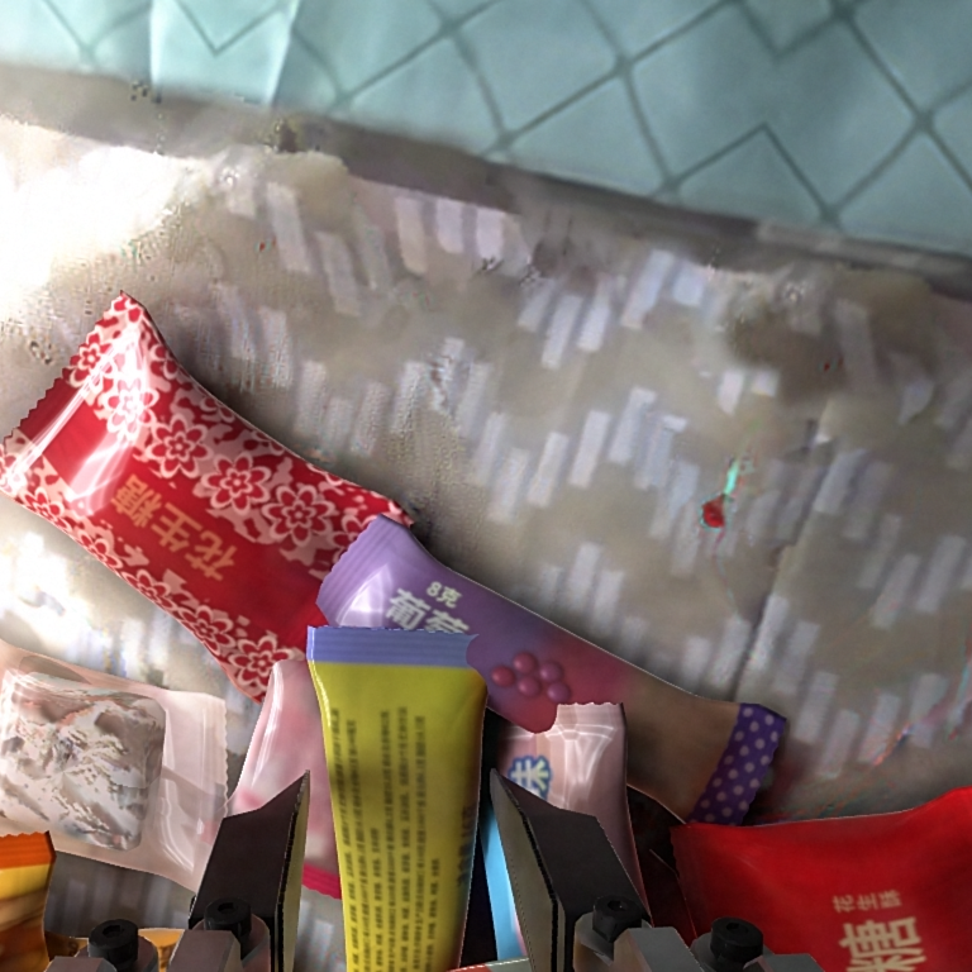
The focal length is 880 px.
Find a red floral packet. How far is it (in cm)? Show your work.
Position in the image: (285, 524)
Edges: (53, 382), (317, 596)
Size in pixels = √((317 − 53)² + (596 − 382)²) = 340 px
Physical size ≈ 7.0 cm
Distance from the camera = focal length × physical size ÷ size in pixels = 880 × 7.0 ÷ 340 = 18.1 cm
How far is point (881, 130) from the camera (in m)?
0.17
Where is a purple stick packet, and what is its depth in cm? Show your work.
Position in the image: (409, 590)
Edges: (333, 568), (760, 783)
Size in pixels = √((760 − 333)² + (783 − 568)²) = 478 px
Physical size ≈ 9.8 cm
Distance from the camera = focal length × physical size ÷ size in pixels = 880 × 9.8 ÷ 478 = 18.0 cm
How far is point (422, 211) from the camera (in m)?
0.18
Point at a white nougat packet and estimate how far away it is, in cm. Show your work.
Position in the image: (48, 754)
Edges: (60, 851), (106, 673)
Size in pixels = √((106 − 60)² + (851 − 673)²) = 184 px
Physical size ≈ 4.0 cm
Distance from the camera = focal length × physical size ÷ size in pixels = 880 × 4.0 ÷ 184 = 19.1 cm
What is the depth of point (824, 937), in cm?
16.7
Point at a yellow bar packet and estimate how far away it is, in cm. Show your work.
Position in the image: (398, 853)
Edges: (330, 798), (479, 798)
Size in pixels = 479 − 330 = 149 px
Physical size ≈ 3.0 cm
Distance from the camera = focal length × physical size ÷ size in pixels = 880 × 3.0 ÷ 149 = 17.7 cm
